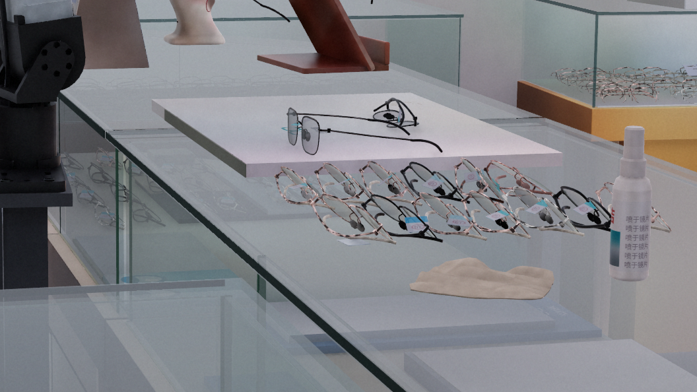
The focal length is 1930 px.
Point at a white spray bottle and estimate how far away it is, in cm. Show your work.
Position in the image: (631, 242)
Edge pixels: (628, 281), (632, 177)
Size in the image = √((632 - 628)² + (281 - 177)²) = 104 px
True size ≈ 7.9 cm
Depth = focal length × true size / size in the image = 1930 × 7.9 / 104 = 146.6 cm
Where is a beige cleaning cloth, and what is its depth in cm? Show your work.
Position in the image: (444, 282)
Edge pixels: (420, 272), (551, 287)
Size in the image = √((551 - 420)² + (287 - 272)²) = 132 px
True size ≈ 9.8 cm
Depth = focal length × true size / size in the image = 1930 × 9.8 / 132 = 143.3 cm
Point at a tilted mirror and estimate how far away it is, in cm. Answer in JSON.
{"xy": [331, 39], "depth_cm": 287.1}
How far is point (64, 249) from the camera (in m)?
2.618
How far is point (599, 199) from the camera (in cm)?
174.6
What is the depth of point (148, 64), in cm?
282.9
